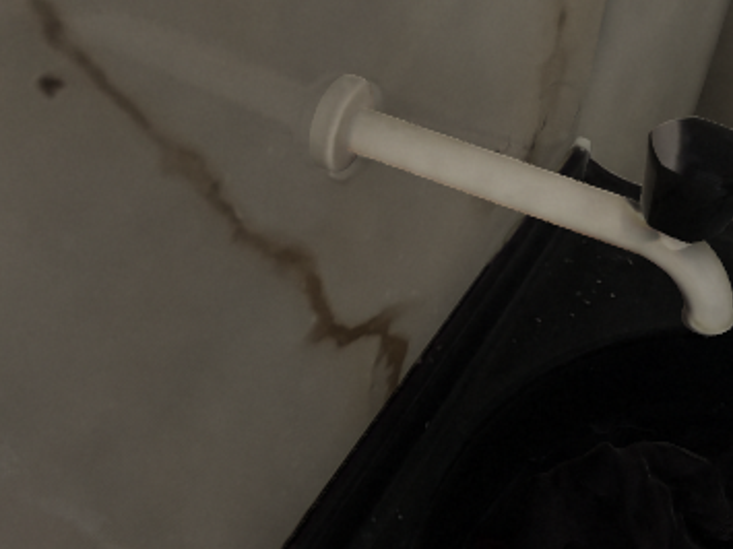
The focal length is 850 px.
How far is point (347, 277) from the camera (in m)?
0.37
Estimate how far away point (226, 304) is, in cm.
28.6
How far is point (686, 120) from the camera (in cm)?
26.5
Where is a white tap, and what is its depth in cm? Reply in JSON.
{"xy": [511, 178], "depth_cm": 28.6}
